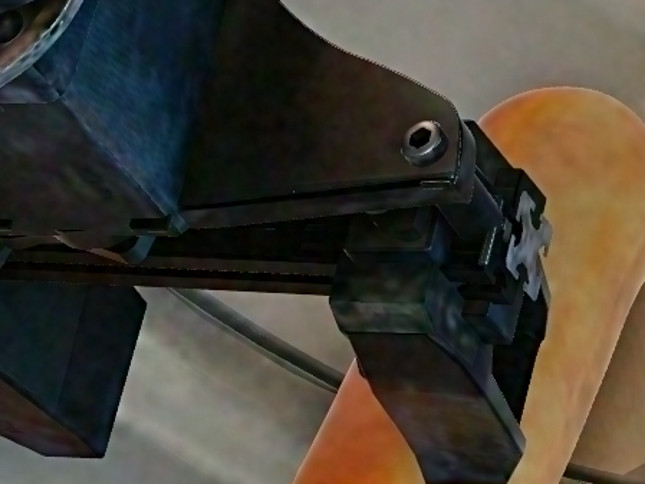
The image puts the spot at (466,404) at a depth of 28.2 inches.
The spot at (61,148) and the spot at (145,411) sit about 5.5 inches from each other.
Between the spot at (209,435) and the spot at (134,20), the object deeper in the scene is the spot at (209,435).
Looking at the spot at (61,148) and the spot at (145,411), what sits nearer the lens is the spot at (61,148).
